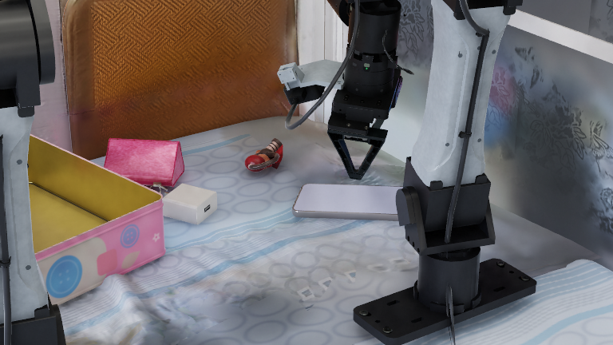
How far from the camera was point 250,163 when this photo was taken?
1.551 meters

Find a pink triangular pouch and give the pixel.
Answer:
(165, 166)

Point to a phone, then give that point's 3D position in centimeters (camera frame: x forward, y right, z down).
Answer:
(342,203), at (145.4, 4.3, 3.8)

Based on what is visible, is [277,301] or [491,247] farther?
[491,247]

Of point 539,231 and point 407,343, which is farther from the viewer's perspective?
point 539,231

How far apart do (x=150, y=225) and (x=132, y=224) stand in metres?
0.028

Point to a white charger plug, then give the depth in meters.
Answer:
(187, 200), 1.439 meters

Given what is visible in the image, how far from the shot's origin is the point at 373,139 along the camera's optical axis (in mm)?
1343

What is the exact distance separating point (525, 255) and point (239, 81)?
515 millimetres

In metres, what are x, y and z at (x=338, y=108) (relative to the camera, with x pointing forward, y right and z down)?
(1.351, 0.036, -0.073)

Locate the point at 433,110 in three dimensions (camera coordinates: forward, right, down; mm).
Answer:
(1141, 122, -59)

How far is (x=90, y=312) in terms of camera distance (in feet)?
4.095

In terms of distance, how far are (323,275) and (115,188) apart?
10.72 inches

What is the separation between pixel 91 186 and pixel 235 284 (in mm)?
244

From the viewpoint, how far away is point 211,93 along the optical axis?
1.671 m

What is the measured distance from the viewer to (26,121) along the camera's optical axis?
0.849 m

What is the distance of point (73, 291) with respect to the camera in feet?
4.138

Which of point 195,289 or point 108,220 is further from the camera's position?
point 108,220

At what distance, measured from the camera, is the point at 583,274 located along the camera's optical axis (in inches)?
52.58

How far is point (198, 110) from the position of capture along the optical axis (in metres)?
1.670
